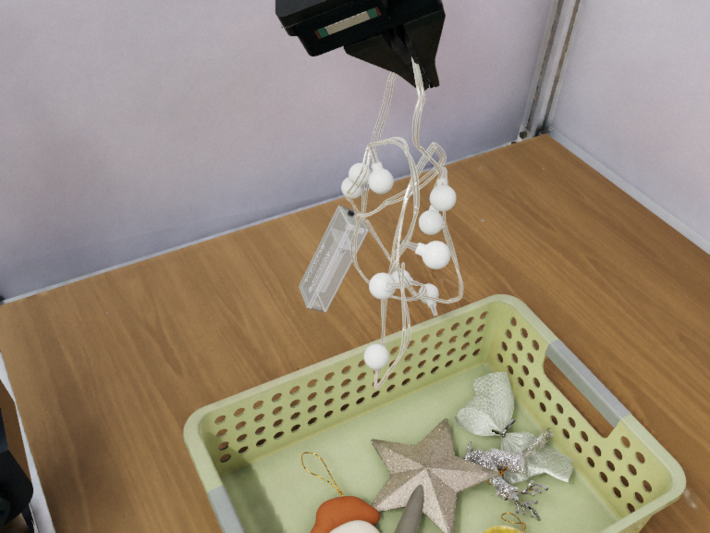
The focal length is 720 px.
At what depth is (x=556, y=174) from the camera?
0.899 m

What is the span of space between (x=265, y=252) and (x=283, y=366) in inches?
6.15

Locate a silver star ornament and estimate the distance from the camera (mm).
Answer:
(412,481), 554 mm

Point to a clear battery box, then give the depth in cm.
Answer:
[323, 273], 53.8 cm

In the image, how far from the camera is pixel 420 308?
71.6cm

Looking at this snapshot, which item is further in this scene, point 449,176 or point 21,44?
point 449,176

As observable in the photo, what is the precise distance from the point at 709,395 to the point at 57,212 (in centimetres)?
65.2

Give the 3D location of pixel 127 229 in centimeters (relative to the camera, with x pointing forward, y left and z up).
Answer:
(78.8, 24.9, 4.0)

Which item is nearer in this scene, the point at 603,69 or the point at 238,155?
the point at 238,155

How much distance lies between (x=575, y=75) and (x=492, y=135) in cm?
13.4

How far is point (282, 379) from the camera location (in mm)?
536

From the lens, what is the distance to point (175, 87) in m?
0.710

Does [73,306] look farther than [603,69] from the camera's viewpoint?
No

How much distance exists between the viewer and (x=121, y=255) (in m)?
0.807

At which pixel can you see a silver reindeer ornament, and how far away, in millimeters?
(495, 457), 573 millimeters

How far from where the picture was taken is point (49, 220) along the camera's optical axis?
2.401 feet

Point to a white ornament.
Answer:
(366,514)

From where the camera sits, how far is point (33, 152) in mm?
677

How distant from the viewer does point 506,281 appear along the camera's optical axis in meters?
0.751

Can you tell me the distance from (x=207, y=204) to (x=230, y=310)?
0.175 meters

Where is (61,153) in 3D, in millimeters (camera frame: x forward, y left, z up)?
(692, 282, 109)
